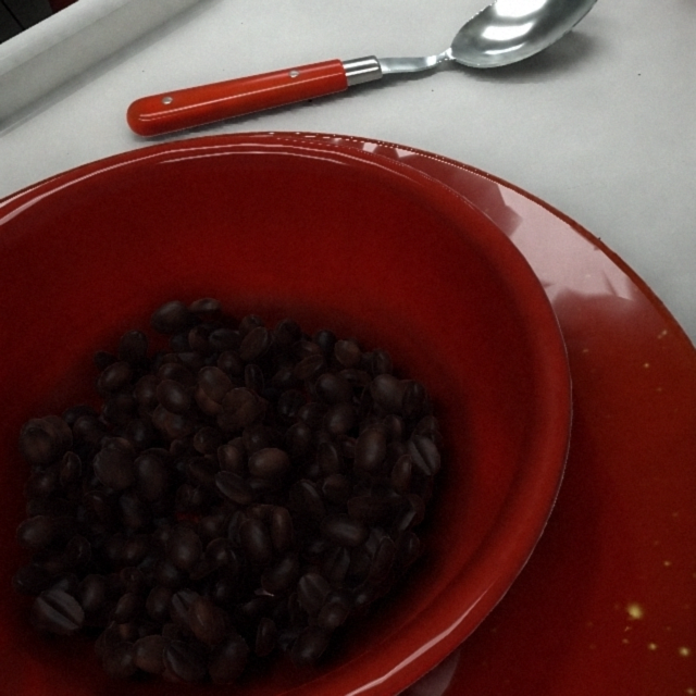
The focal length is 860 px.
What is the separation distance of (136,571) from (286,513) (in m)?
0.039

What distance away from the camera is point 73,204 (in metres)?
0.231

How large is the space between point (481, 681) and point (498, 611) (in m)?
0.017

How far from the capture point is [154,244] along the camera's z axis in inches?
9.66

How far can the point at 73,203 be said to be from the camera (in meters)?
0.230

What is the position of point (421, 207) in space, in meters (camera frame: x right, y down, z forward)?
(0.019, -0.036, 0.218)

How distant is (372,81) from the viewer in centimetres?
34.7

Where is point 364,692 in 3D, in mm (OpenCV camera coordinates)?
(3, 57, 142)

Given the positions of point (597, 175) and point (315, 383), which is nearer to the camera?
point (315, 383)

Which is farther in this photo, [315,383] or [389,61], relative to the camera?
[389,61]

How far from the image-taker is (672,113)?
32.1 centimetres

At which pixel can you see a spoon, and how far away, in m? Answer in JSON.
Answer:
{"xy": [507, 39], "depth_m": 0.353}

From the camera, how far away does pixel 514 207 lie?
0.264m

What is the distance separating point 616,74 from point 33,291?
0.238m

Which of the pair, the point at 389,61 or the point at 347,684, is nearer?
the point at 347,684

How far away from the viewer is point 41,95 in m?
0.350

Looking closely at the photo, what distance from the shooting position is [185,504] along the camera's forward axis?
217 mm

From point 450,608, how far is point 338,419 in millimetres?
81
